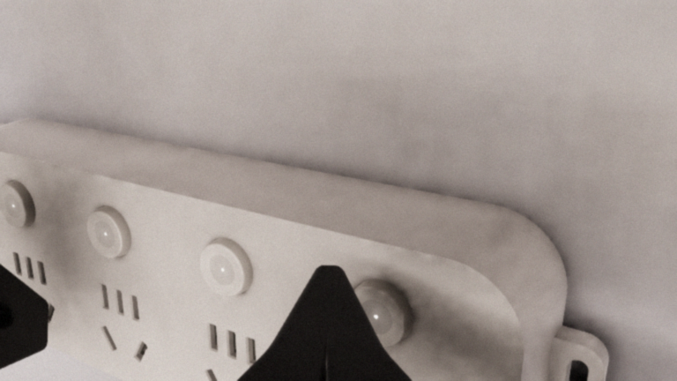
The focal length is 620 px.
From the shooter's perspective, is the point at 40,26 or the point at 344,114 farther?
the point at 40,26

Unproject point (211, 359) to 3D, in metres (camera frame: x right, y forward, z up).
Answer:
(-0.034, 0.165, -0.045)

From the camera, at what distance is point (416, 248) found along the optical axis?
0.12 metres

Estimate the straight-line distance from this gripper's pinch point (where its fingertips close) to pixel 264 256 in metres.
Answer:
0.03

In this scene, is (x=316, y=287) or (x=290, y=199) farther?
(x=290, y=199)

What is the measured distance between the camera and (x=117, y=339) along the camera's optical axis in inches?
7.26

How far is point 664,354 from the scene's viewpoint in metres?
0.13

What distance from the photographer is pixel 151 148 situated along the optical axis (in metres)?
0.19

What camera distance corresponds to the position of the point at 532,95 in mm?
133

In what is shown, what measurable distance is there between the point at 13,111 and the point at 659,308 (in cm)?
22.2

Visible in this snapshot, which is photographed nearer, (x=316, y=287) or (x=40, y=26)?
(x=316, y=287)

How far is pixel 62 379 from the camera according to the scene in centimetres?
26.8

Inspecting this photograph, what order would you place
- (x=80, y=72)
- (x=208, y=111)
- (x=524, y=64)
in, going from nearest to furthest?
(x=524, y=64), (x=208, y=111), (x=80, y=72)

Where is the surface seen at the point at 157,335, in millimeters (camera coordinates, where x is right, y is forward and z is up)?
(-51, 174, -41)

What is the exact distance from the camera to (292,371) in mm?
74

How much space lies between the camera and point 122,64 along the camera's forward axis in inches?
7.66

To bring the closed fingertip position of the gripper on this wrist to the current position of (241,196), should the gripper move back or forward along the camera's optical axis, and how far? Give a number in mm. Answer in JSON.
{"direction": "forward", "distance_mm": 34}

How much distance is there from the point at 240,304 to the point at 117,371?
63 mm

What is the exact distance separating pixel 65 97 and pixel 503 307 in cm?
16.8

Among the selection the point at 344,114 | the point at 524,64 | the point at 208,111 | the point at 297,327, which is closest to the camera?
the point at 297,327

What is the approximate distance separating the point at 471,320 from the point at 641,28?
65 millimetres

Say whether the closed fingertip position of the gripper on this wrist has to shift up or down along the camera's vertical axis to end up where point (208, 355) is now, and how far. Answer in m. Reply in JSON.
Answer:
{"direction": "down", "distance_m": 0.025}

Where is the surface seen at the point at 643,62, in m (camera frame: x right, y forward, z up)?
(0.059, 0.120, 0.025)

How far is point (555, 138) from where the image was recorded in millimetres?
133

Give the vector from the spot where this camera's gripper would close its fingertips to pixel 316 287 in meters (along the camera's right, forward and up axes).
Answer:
(-0.002, -0.017, 0.003)

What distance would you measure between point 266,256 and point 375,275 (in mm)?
29
